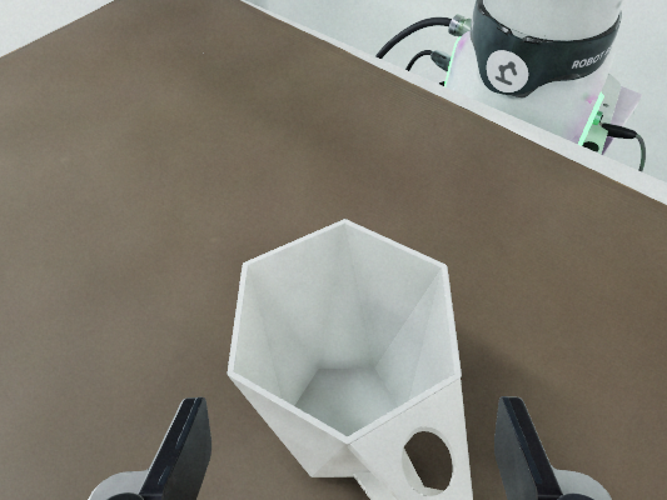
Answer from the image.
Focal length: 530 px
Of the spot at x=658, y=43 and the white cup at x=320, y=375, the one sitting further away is the spot at x=658, y=43.
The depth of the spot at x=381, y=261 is 0.21 m.
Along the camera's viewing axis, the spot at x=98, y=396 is 0.28 m out.
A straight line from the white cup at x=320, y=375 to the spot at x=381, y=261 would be 0.09 m long.
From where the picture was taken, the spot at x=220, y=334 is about 0.30 m away.
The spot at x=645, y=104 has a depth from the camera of 0.91 m.
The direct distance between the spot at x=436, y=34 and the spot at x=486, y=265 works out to 0.92 m.
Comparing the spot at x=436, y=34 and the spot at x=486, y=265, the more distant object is the spot at x=436, y=34.
